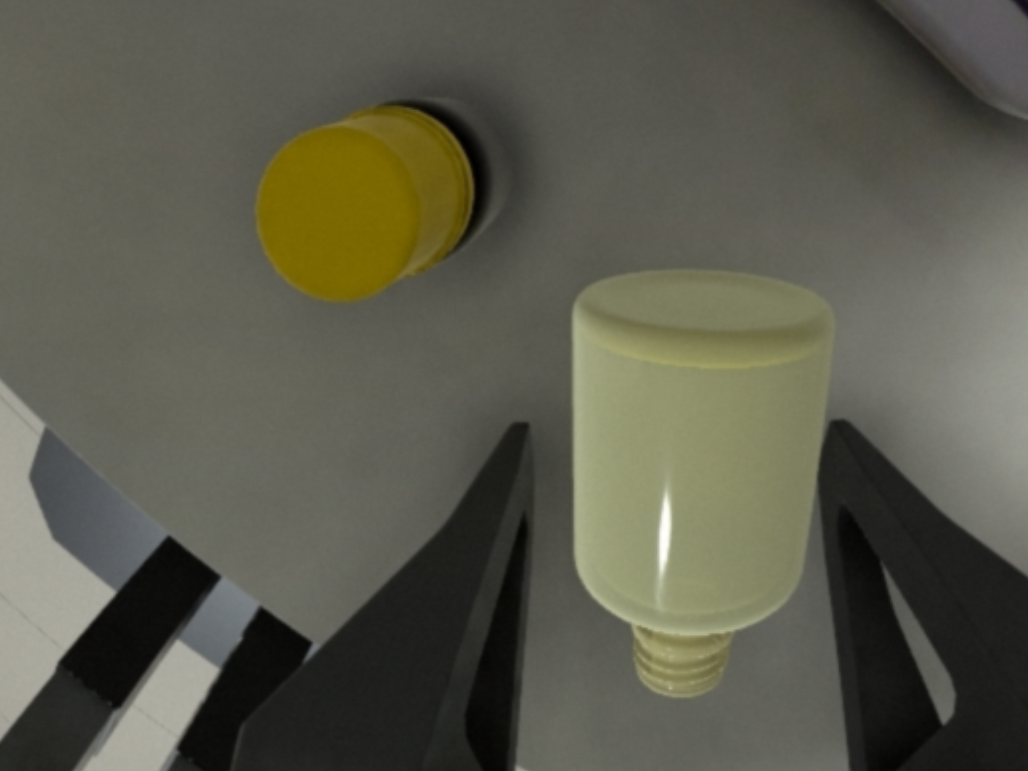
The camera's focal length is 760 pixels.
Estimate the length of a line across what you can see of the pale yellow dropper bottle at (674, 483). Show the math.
Real size ≈ 3.7 cm
Edge pixels: (573, 483), (816, 483)
Size in pixels = 816 - 573 = 243 px
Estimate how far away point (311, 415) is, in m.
0.142
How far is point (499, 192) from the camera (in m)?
0.112
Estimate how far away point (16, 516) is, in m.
1.015
